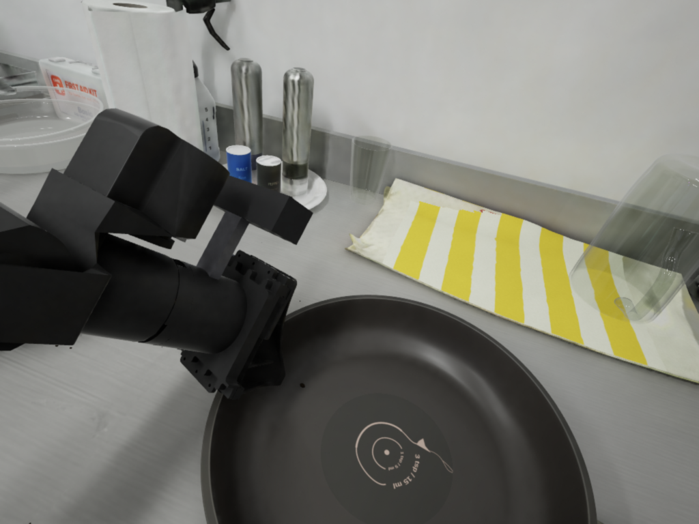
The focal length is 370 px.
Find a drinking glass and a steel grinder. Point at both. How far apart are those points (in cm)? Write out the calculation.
Drinking glass: at (363, 159), depth: about 65.7 cm
Steel grinder: at (296, 170), depth: about 67.6 cm
Difference in the image plane: about 12.3 cm
Depth difference = 67.6 - 65.7 = 1.9 cm
Straight-line distance = sqrt(difference in the image plane^2 + depth difference^2) = sqrt(12.3^2 + 1.9^2) = 12.4 cm
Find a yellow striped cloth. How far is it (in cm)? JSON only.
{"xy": [437, 226], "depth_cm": 68.4}
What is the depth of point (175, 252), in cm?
54.2
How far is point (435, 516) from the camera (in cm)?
31.0
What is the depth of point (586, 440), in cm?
38.7
